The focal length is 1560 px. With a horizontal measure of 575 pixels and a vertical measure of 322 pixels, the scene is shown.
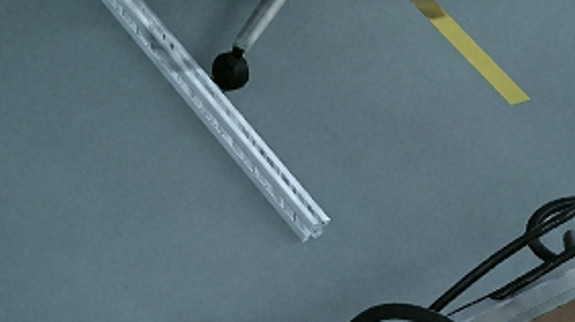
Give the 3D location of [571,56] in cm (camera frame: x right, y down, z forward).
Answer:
(44.5, -16.5, 243.2)

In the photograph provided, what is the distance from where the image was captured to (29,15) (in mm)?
1889

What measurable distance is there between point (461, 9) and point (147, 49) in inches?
25.05

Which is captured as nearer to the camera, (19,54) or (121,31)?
(19,54)

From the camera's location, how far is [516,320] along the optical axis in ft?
2.080

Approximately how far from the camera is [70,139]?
5.765 ft

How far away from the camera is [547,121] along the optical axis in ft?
7.399

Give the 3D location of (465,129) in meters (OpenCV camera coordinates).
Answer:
(0.246, -0.044, 2.141)

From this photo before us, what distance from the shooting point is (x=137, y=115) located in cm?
184.3

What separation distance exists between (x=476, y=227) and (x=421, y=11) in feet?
1.498

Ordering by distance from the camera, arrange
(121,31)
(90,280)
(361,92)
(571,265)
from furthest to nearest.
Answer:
(361,92), (121,31), (90,280), (571,265)

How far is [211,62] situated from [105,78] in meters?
0.173

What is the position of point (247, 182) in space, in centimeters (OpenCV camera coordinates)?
(-4.7, 2.5, 184.3)

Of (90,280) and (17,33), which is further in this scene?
(17,33)

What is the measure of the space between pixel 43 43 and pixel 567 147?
0.791m

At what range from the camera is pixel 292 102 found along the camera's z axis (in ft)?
6.568

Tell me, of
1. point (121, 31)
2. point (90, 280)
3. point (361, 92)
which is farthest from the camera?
point (361, 92)

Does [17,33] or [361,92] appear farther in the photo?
[361,92]

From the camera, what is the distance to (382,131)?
2.046 meters

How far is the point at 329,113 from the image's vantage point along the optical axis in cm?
202.2

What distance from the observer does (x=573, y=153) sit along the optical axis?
2223 mm

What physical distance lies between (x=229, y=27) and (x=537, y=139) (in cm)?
47.7

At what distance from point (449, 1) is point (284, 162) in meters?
0.594
